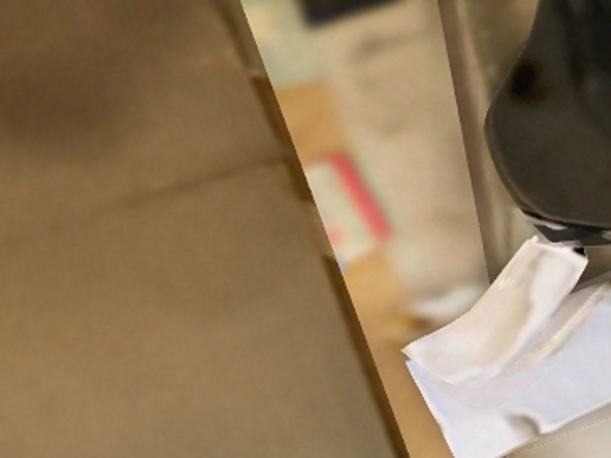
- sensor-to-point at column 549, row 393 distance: 649 mm
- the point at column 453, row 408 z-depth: 667 mm
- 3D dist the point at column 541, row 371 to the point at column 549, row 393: 18 mm
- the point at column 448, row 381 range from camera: 659 mm
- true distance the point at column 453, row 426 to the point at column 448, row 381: 20 mm
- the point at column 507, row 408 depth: 651 mm
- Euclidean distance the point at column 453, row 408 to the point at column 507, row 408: 27 mm
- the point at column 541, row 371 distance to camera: 665 mm
